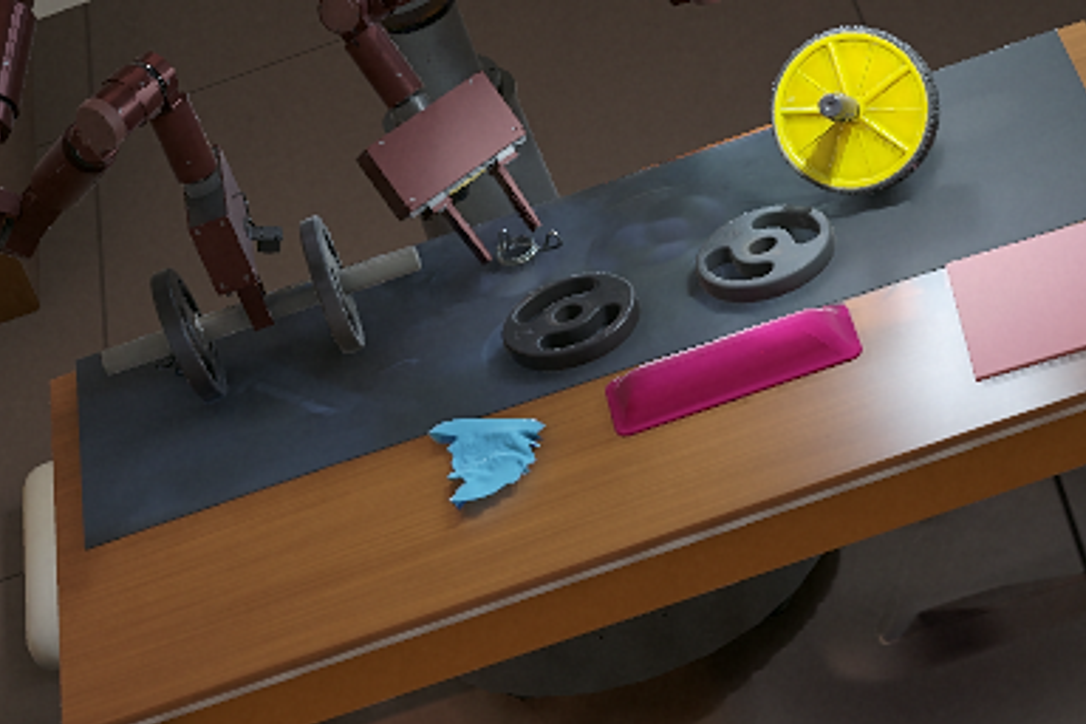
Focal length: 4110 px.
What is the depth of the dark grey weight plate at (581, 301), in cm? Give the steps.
Real span ≈ 14.6 cm
Edge pixels: (503, 344), (639, 299)
Span in the image = sqrt((639 - 503)^2 + (344 - 299)^2) = 143 px
Depth = focal length * real span / span in the image = 4110 * 14.6 / 143 = 419.6 cm
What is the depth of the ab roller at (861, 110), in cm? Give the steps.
Real span ≈ 17.4 cm
Edge pixels: (769, 110), (938, 110)
Span in the image = 938 - 769 = 169 px
Depth = focal length * real span / span in the image = 4110 * 17.4 / 169 = 423.2 cm
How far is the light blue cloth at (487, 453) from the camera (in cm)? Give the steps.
Real span ≈ 9.1 cm
Edge pixels: (453, 466), (539, 436)
Span in the image = sqrt((539 - 453)^2 + (466 - 436)^2) = 91 px
Depth = focal length * real span / span in the image = 4110 * 9.1 / 91 = 411.0 cm
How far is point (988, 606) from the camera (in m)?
4.844
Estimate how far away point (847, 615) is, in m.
4.922
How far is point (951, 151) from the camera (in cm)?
425.6
